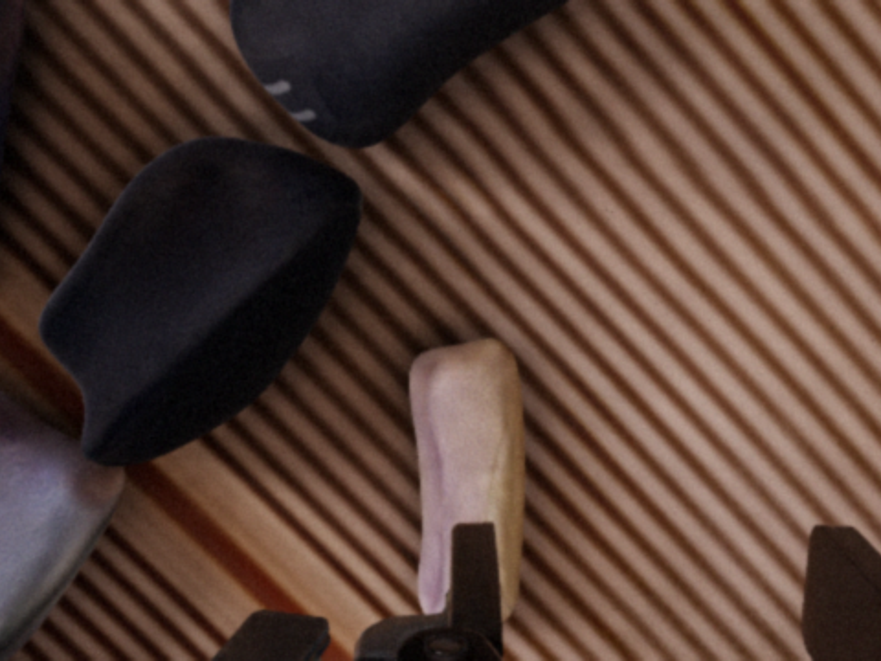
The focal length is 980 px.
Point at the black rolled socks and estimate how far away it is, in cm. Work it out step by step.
Position in the image: (138, 329)
Edges: (84, 455), (291, 150)
Apparent size = sqrt((291 - 84)^2 + (455 - 150)^2) = 369 px
True size: about 8.3 cm
Distance = focal length * true size / apparent size = 980 * 8.3 / 369 = 22.0 cm
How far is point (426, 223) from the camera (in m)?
0.247
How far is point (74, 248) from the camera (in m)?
0.248
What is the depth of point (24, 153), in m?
0.244
